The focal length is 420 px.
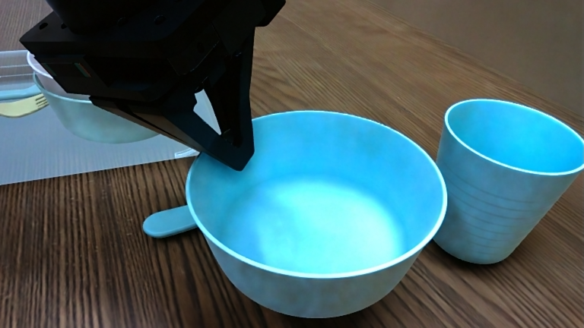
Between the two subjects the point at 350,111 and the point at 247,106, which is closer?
the point at 247,106

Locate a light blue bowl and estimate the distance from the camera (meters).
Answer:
[269, 223], 0.232 meters

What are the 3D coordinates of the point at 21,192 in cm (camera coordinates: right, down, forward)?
(-18.6, 2.0, 28.9)

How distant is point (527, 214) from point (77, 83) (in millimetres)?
231

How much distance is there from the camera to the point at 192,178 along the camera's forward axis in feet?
0.640

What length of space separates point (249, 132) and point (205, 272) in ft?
0.289

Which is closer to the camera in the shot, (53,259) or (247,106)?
(247,106)

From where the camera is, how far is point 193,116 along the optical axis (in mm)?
177

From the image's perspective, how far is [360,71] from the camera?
1.592 ft

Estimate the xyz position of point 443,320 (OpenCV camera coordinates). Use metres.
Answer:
(0.084, 0.087, 0.233)

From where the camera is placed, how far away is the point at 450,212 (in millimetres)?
248

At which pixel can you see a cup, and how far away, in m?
(501, 196), 0.219 m

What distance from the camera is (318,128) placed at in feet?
0.804

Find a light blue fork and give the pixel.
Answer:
[157, 227]

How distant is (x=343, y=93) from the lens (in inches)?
17.27

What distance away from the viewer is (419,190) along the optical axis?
0.690 feet

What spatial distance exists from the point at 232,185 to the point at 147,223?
70 mm

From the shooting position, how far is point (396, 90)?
453 mm

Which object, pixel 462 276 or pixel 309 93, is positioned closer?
pixel 462 276

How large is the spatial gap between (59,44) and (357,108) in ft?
0.976
